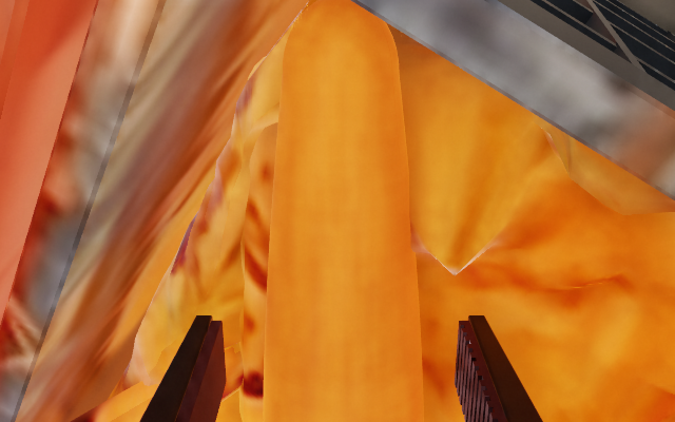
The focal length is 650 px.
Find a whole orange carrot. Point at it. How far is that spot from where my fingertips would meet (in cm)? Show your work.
Where the fingertips would meet: pixel (340, 340), depth ≈ 19.6 cm
Whole orange carrot: pixel (345, 48), depth ≈ 16.1 cm
Forward = object depth - fingertip depth = 16.1 - 19.6 = -3.5 cm
Right of the fingertips ≈ 0.1 cm
Down from the fingertips ≈ -7.9 cm
Total distance = sqrt(forward^2 + right^2 + down^2) = sqrt((-3.5)^2 + 0.1^2 + (-7.9)^2) = 8.6 cm
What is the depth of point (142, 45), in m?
0.140
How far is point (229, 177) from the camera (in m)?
0.206
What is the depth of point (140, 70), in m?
0.144
